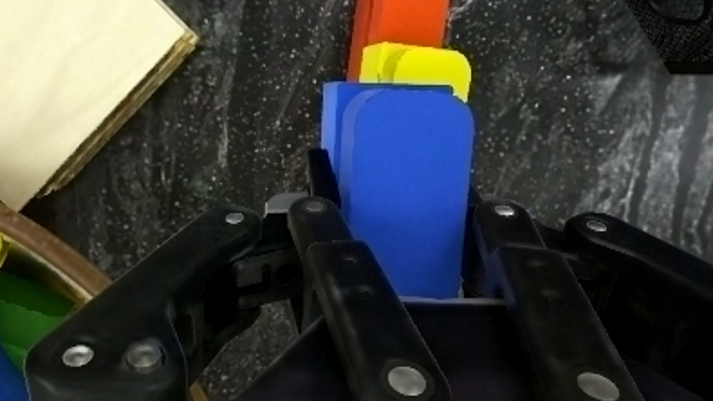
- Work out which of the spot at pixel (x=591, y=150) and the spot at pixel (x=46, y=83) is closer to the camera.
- the spot at pixel (x=46, y=83)
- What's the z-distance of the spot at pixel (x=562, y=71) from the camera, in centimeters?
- 30.9 centimeters
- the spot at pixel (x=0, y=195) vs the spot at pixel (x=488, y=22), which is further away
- the spot at pixel (x=488, y=22)
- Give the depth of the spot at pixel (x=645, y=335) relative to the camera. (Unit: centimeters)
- 12.9 centimeters
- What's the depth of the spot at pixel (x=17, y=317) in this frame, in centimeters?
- 25.2 centimeters
